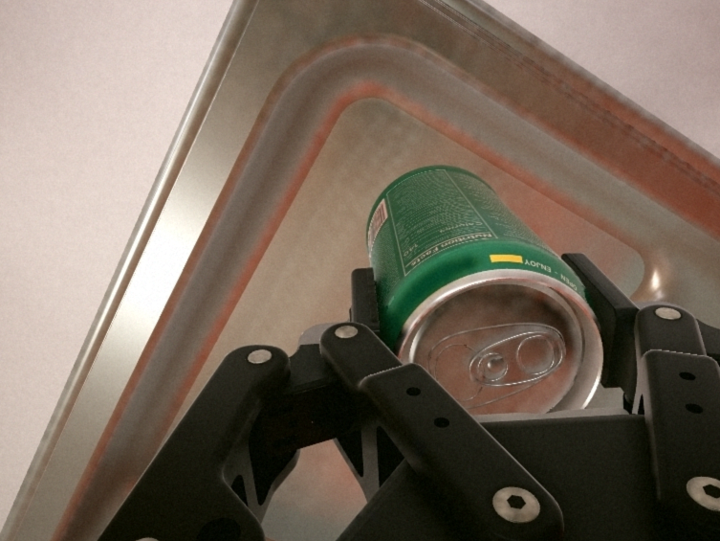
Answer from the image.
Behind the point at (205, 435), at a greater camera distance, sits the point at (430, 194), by 8.3cm.
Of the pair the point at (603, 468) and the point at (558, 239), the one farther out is the point at (558, 239).
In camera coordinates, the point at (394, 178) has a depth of 36.1cm.
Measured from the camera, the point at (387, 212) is 19.2cm away.
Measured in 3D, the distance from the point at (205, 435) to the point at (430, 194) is 10.9cm.
